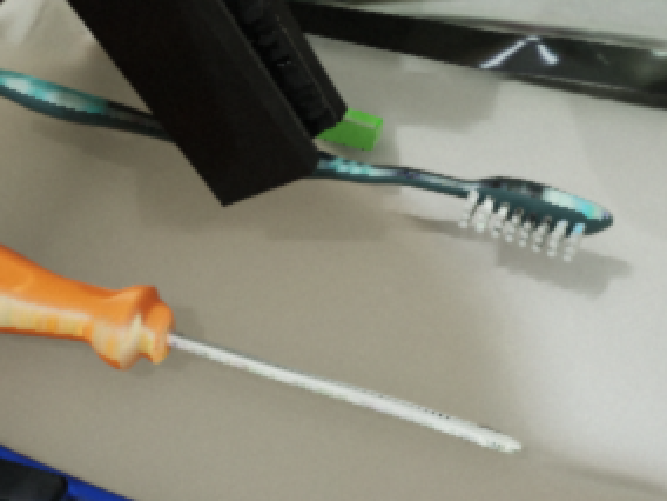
| 3D distance between the orange screwdriver at (52, 304) and pixel (252, 158) | 57 millimetres. |
| the orange screwdriver at (52, 304) depth | 190 millimetres. |
| pixel (196, 17) depth (from camera) | 178 millimetres. |
